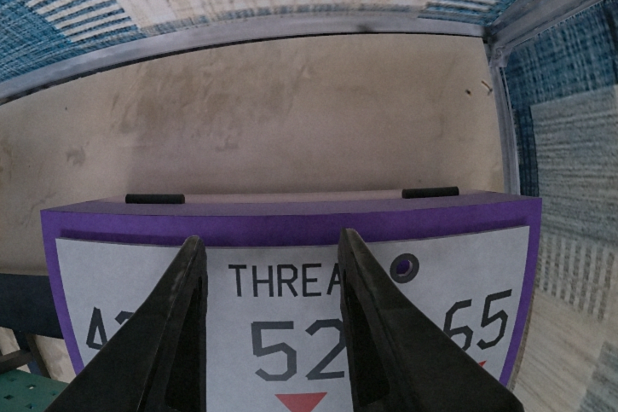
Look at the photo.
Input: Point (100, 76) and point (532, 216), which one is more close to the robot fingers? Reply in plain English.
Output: Of point (100, 76) and point (532, 216), the one with less distance to the fingertips is point (532, 216).
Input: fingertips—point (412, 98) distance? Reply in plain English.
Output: Point (412, 98) lies roughly 18.1 cm from the fingertips.
